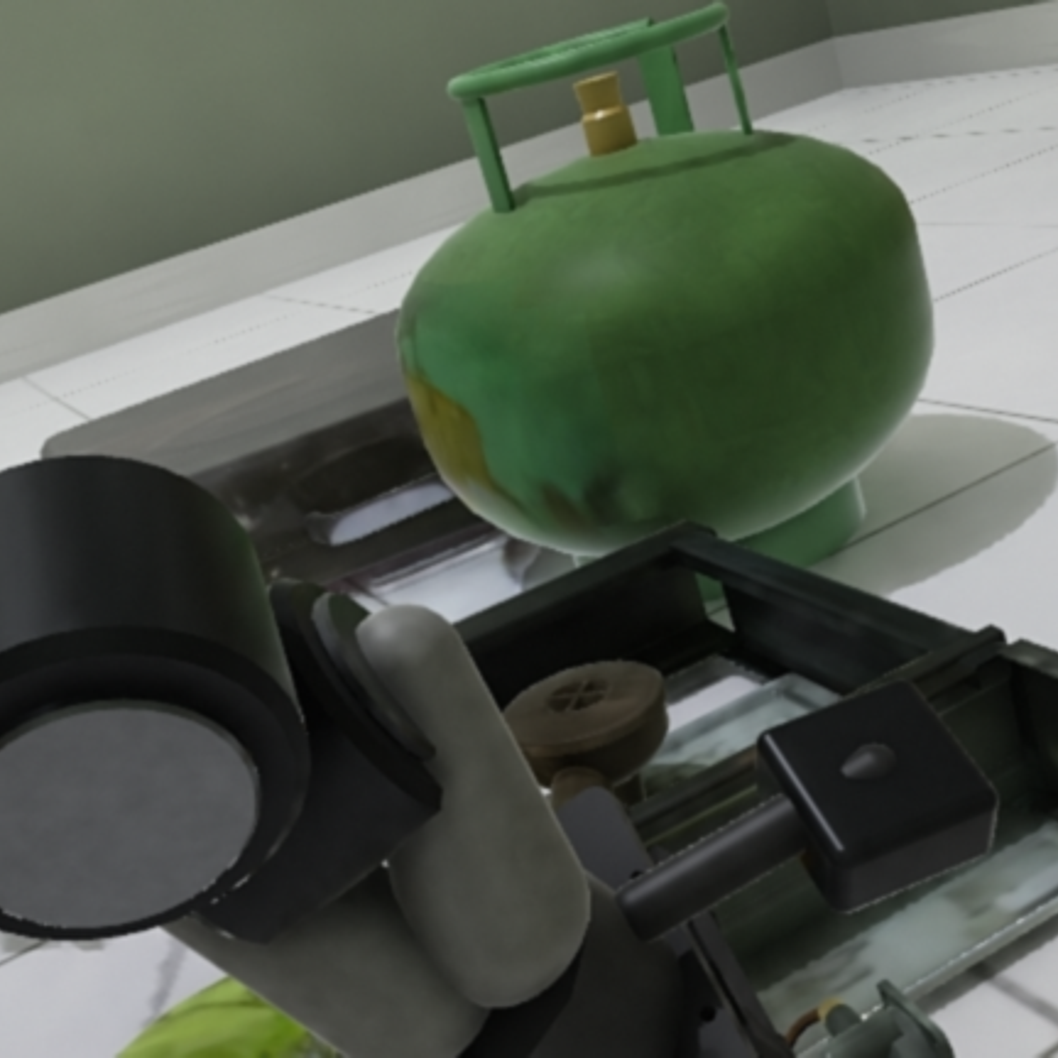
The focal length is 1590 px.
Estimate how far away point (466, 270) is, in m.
0.847
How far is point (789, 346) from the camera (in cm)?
79.5
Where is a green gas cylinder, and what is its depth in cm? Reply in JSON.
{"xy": [686, 334], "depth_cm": 78.1}
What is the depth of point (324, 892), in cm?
31.0
